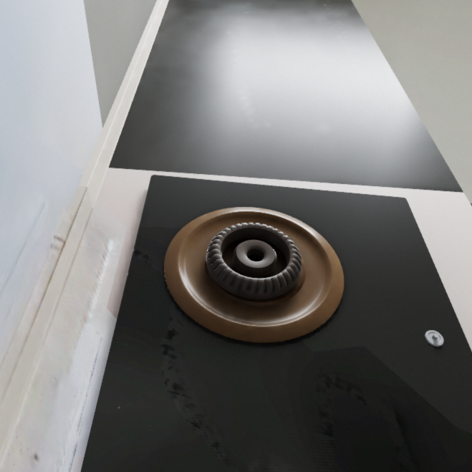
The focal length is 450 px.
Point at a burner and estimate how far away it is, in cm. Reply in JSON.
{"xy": [225, 273], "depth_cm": 51.5}
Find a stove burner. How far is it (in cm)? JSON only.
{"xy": [303, 312], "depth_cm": 51.7}
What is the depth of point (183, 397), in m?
0.43
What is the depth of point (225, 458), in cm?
39.3
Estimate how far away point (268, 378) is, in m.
0.46
